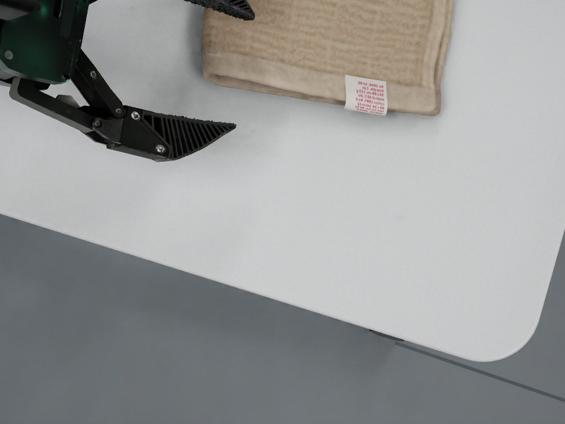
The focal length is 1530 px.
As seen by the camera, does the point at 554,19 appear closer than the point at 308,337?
Yes

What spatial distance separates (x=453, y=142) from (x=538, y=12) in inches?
4.19

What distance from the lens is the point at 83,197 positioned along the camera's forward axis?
3.292ft

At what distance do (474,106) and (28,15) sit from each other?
310 millimetres

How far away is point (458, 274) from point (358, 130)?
11.6cm

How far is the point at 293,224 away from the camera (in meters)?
1.006

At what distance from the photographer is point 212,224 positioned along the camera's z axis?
100.4cm

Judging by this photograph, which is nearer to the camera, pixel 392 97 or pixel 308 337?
pixel 392 97

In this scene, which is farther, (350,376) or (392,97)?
(350,376)

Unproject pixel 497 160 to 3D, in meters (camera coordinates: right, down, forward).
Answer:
(0.142, -0.034, 1.017)

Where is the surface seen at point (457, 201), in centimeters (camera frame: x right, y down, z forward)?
(11.5, -0.7, 101.2)

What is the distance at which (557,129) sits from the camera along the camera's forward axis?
1.021 meters

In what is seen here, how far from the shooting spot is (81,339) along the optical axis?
1.769 metres

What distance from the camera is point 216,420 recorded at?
1763 millimetres

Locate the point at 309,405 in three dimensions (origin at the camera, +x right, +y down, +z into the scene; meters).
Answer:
(0.031, 0.224, 1.771)

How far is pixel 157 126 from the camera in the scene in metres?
0.937

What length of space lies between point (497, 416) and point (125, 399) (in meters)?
0.431

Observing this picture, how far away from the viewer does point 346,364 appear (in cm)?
178.0

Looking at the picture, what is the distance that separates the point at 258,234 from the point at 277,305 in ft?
2.586

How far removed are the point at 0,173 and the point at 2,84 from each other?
9.5 centimetres

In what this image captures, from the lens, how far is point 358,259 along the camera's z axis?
1004 mm
